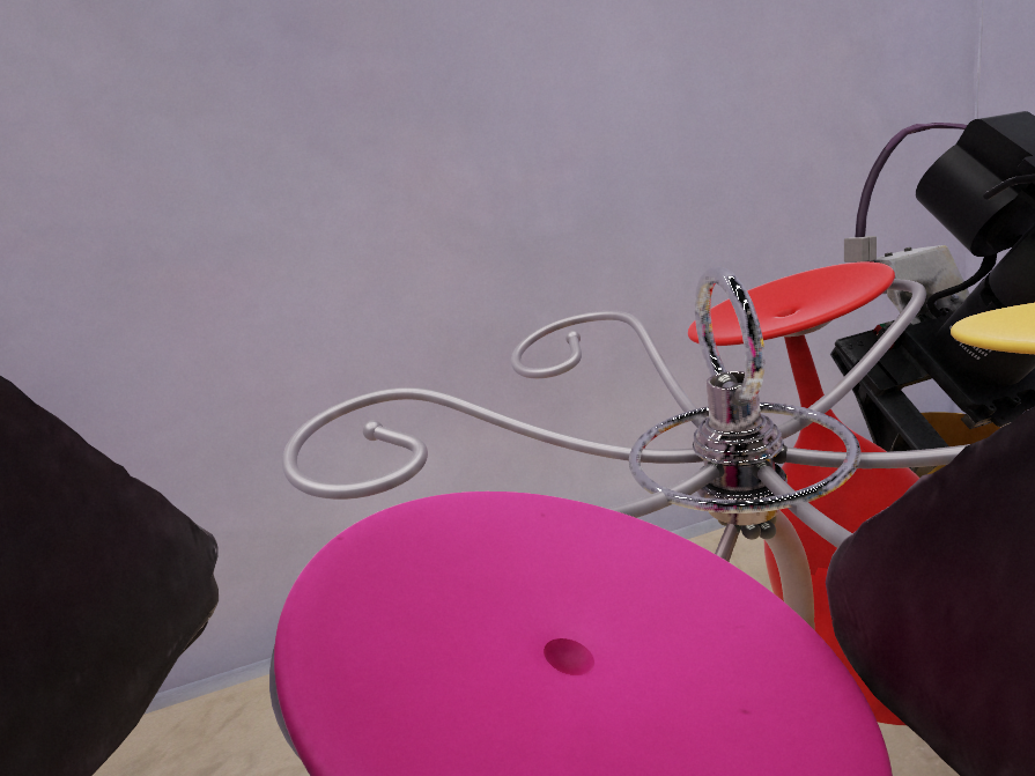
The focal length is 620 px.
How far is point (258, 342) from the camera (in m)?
0.55
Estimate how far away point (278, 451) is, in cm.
58.2
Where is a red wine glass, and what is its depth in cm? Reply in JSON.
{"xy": [821, 297], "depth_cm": 23.9}
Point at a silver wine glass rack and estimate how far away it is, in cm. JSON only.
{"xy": [753, 509], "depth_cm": 14.0}
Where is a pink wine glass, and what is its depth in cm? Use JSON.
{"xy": [539, 759], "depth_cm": 6.5}
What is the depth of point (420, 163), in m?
0.55
